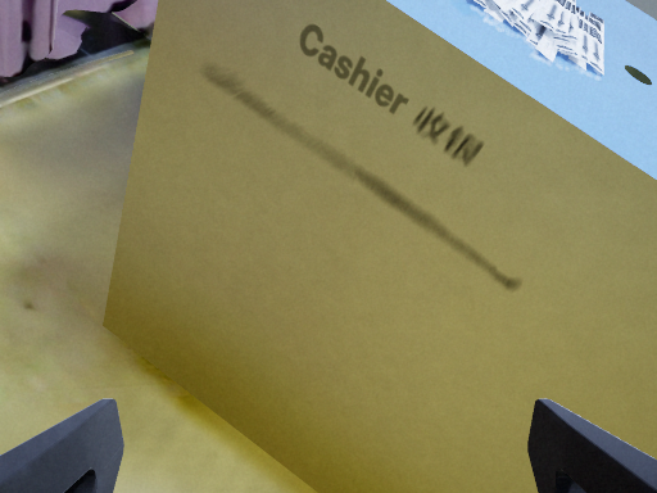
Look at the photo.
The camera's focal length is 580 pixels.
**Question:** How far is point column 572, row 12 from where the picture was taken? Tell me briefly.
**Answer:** Point column 572, row 12 lies at roughly 76.1cm from the camera.

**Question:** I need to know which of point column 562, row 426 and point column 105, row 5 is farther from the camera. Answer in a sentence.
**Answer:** Depth comparison of point column 562, row 426 and point column 105, row 5: the farther is point column 105, row 5.

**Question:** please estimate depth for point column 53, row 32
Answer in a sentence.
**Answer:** The distance from the camera to point column 53, row 32 comes out to 155.0cm.

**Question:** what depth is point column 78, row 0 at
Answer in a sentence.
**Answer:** The range from the camera to point column 78, row 0 is 168.2cm.

